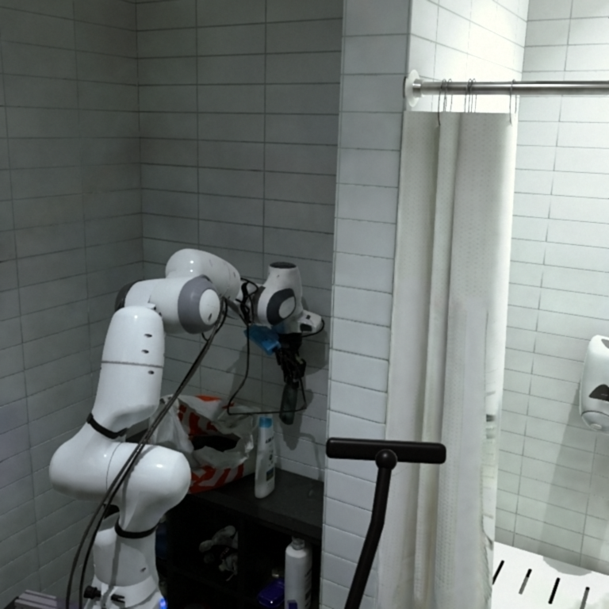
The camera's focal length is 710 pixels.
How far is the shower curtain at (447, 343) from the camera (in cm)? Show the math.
Actual size ≈ 23.4 cm
Edges: (390, 340), (504, 346)
Size in pixels = √((504 − 390)² + (346 − 340)²) = 114 px
Depth = focal length × actual size / size in pixels = 710 × 23.4 / 114 = 145.7 cm
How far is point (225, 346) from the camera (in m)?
2.08
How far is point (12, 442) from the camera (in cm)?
185.2
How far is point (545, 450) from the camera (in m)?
2.39
